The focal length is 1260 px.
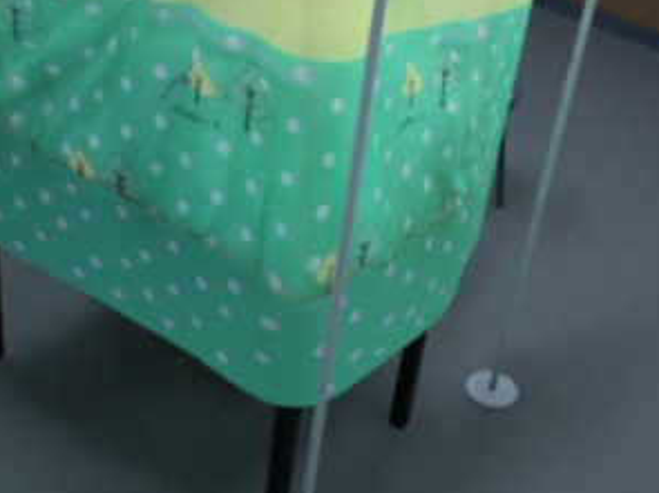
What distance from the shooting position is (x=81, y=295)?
11.288ft

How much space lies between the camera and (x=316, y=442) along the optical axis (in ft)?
7.728

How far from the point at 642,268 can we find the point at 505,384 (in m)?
0.783

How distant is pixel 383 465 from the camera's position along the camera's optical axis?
9.982 ft

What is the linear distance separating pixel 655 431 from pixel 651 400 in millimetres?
122

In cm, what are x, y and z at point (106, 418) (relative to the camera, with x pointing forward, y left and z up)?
(307.1, 53.9, -41.6)

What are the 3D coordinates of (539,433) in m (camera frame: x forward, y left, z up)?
(3.192, -0.536, -0.479)

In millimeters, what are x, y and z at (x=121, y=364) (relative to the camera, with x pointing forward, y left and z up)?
(3233, 527, -301)

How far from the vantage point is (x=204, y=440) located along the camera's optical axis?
9.992 ft

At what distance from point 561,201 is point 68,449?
1.881 metres

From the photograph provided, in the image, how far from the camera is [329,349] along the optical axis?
87.46 inches

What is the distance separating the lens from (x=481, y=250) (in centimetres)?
382.6

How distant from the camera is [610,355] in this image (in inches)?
137.11

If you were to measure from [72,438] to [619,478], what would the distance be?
4.378ft

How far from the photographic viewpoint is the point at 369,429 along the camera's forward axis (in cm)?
313.8

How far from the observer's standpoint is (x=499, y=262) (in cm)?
378.9
